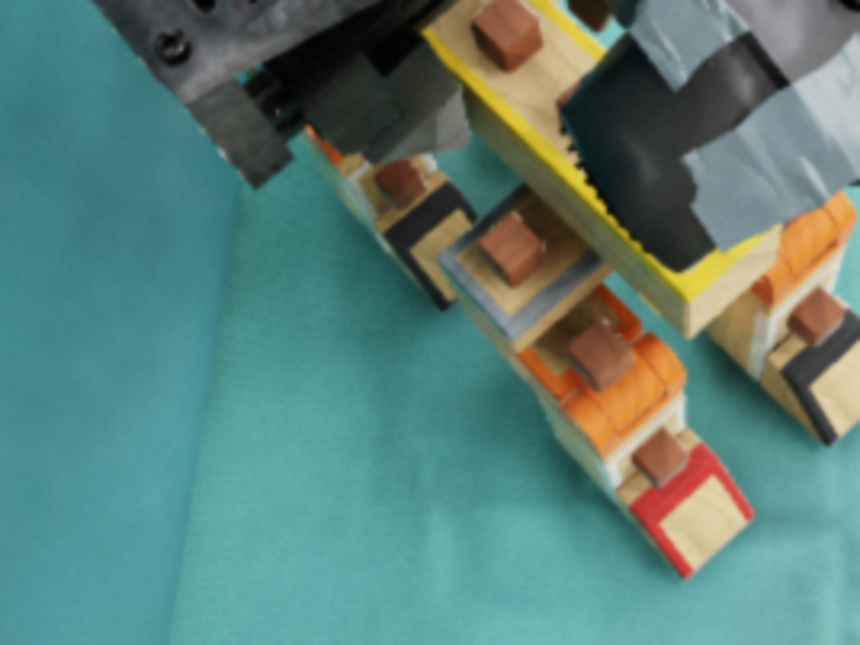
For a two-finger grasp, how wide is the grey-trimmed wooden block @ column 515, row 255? 3.3 cm.
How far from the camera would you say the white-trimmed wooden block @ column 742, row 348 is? 37.1 cm.
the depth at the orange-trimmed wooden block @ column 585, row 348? 29.0 cm.
